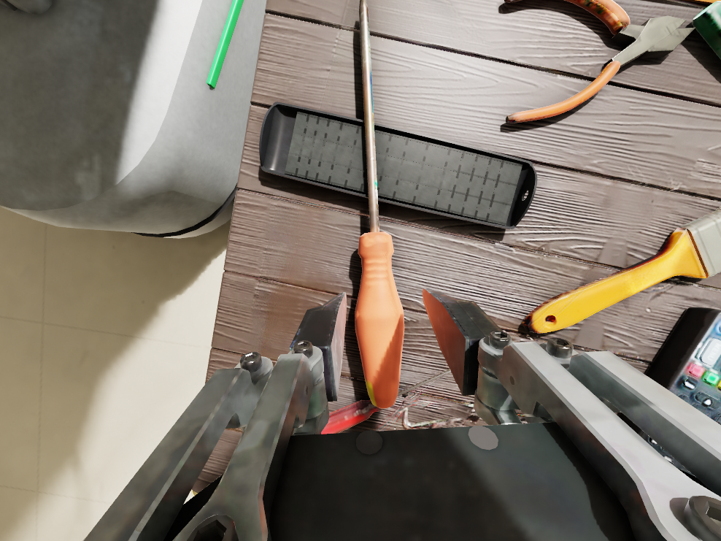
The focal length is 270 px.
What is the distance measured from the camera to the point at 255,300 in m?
0.186

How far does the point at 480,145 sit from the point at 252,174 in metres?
0.151

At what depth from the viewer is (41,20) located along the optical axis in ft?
0.761

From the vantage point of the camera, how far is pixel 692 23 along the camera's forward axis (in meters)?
0.161

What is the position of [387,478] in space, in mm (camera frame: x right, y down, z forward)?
(4, 31, 40)

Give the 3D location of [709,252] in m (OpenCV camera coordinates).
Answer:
(0.217, -0.011, 0.167)

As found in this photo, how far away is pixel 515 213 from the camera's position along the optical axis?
16.9 cm

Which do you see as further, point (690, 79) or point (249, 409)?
point (690, 79)

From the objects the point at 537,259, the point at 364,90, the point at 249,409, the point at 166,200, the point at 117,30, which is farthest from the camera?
the point at 166,200

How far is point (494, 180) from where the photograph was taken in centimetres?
16.8

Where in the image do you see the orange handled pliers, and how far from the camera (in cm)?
[646, 42], 16.1 cm

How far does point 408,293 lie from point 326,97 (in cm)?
14.0

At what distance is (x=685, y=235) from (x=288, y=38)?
0.279m

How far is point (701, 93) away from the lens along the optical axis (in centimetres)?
16.9

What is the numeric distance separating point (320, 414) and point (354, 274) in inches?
4.52

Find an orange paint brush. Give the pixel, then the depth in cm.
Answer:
(687, 243), 16.7 cm

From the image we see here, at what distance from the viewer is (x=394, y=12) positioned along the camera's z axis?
16.8cm

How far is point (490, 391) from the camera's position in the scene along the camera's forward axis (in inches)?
2.80

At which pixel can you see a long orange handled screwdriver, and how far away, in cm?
[385, 342], 15.4 cm

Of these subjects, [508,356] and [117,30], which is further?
[117,30]
